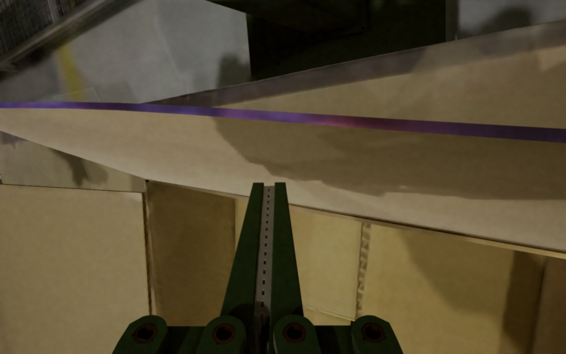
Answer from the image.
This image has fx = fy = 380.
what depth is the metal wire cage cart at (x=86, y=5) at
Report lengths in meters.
About 1.733 meters
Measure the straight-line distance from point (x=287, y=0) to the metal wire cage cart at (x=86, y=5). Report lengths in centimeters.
About 147.1 centimeters
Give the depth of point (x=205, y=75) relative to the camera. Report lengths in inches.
About 64.2 inches
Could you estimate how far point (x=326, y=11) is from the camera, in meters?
About 0.785 meters
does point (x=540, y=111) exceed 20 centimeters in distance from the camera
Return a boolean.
True
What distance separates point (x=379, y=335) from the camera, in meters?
About 0.097 meters
